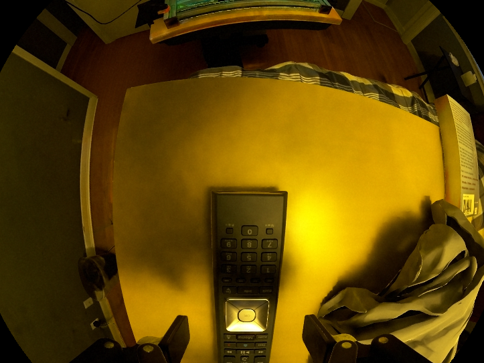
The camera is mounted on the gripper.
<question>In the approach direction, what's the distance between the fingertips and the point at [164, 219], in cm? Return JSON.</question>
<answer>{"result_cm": 2.8}</answer>
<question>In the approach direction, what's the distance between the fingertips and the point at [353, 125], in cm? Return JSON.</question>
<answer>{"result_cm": 1.6}</answer>
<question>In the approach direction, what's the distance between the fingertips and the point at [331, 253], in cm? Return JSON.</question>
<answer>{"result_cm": 3.2}</answer>
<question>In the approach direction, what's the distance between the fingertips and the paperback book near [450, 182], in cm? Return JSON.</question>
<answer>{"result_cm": 1.2}</answer>
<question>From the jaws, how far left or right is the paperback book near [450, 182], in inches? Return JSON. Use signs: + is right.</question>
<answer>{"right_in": 10.9}</answer>
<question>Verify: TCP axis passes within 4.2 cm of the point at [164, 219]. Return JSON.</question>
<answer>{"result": false}</answer>
